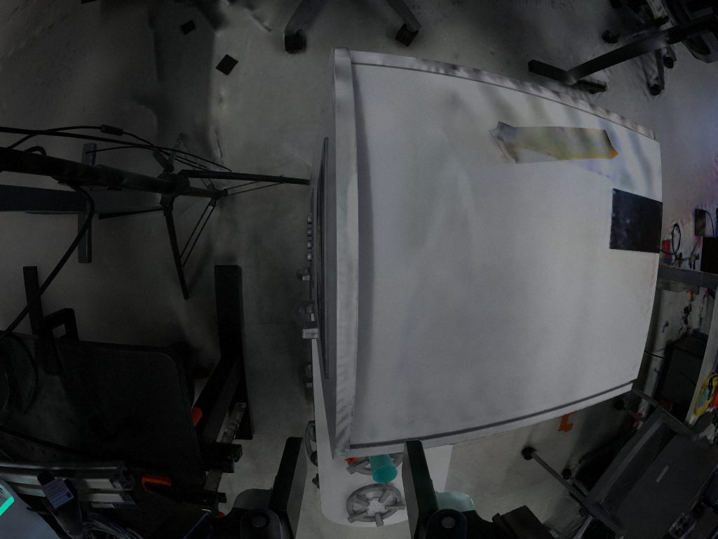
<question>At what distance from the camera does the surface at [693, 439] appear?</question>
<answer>It's roughly 0.678 m from the lens.</answer>
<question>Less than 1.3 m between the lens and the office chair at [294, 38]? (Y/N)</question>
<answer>Y</answer>
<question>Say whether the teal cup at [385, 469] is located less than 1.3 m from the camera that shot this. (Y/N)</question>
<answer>Y</answer>
